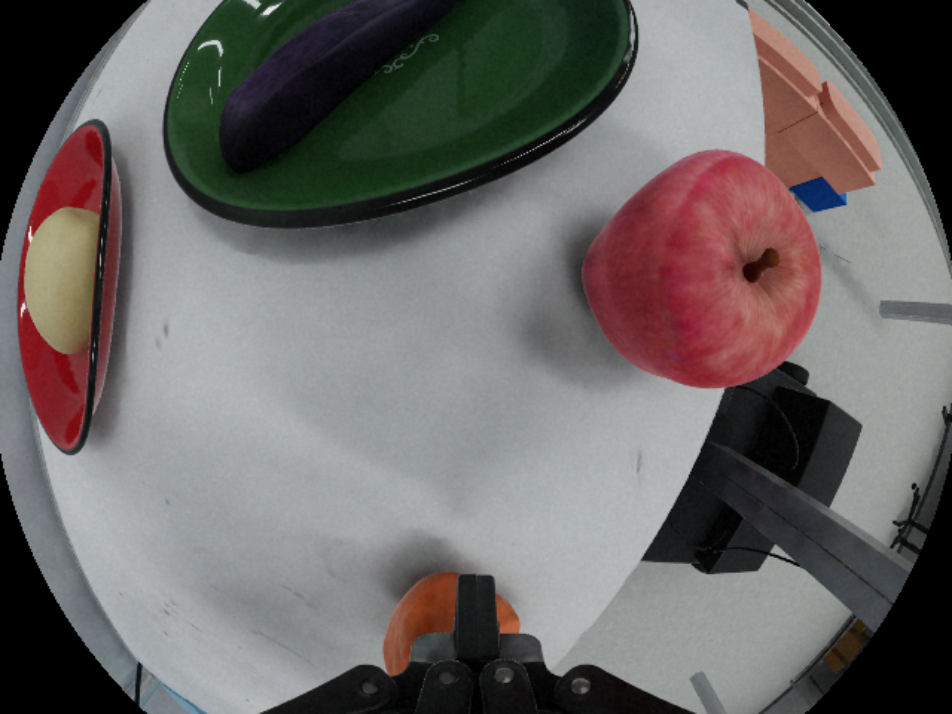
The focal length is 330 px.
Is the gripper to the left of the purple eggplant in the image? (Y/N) N.
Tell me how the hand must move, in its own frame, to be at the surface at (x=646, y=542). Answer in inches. 3.4 to the right / 0.5 down / 1.4 forward
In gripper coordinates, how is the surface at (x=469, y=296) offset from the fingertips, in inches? 0.1 to the left / 4.1 up / 1.4 forward
